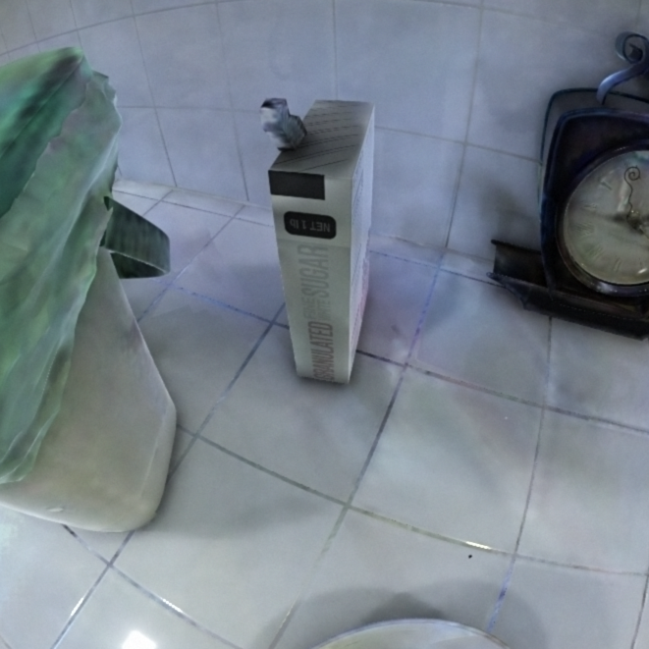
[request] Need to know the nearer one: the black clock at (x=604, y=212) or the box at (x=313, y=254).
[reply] Pretty sure it's the box.
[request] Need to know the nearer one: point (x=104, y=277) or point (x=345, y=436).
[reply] Pretty sure it's point (x=104, y=277).
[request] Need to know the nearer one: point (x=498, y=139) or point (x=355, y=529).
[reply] Pretty sure it's point (x=355, y=529).
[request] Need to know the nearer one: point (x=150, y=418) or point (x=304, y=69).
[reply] Pretty sure it's point (x=150, y=418).
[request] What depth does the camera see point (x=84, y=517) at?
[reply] Its depth is about 6in.
